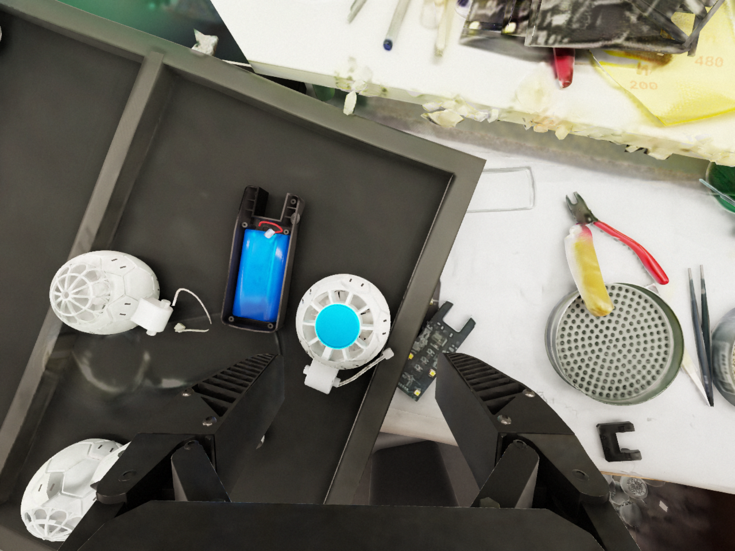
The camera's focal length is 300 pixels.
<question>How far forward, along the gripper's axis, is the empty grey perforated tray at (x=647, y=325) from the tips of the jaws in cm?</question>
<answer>12.8 cm</answer>
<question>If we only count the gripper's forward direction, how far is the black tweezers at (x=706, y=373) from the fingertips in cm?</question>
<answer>12.1 cm</answer>
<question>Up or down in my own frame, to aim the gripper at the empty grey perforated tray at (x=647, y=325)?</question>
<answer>down</answer>
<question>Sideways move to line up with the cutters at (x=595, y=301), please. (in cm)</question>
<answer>right 20.4 cm</answer>
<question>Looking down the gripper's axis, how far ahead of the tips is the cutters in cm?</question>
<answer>10.6 cm</answer>
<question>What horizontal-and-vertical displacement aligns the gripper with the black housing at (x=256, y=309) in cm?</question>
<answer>left 8.1 cm, up 0.8 cm</answer>
